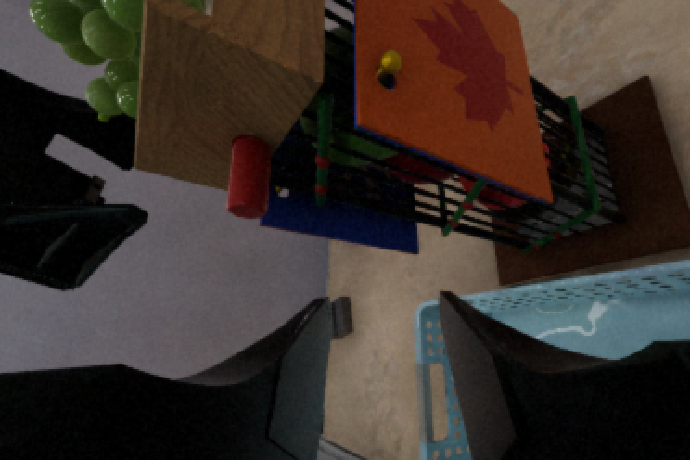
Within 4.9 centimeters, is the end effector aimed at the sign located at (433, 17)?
Nope
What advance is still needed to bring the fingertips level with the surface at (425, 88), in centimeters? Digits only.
7.3
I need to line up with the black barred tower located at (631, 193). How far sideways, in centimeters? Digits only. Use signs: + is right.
+22.1
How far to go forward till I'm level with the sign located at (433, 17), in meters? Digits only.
0.119
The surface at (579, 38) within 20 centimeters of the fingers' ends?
Nope
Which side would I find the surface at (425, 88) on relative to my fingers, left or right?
right
